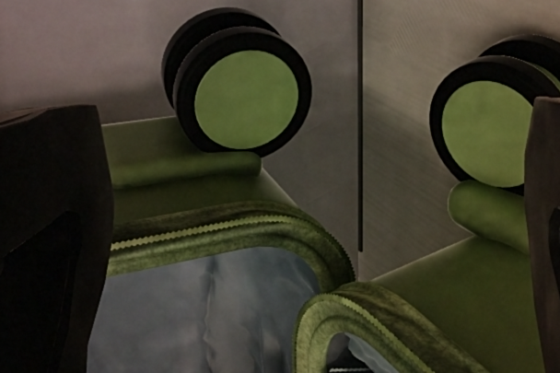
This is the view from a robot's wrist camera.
**Question:** how far forward must the claw go to be level with the spot at (428,320)
In millimetres, please.
**Answer:** 115

**Question:** Would the gripper still be short of the spot at (163,175) after advancing 130 millimetres in the direction it points? Reply YES or NO.
**Answer:** YES

**Question:** Compute the lateral displacement of the spot at (163,175) from the center of the fingertips. In millimetres, please. Use signs: + is right.
**Answer:** -74

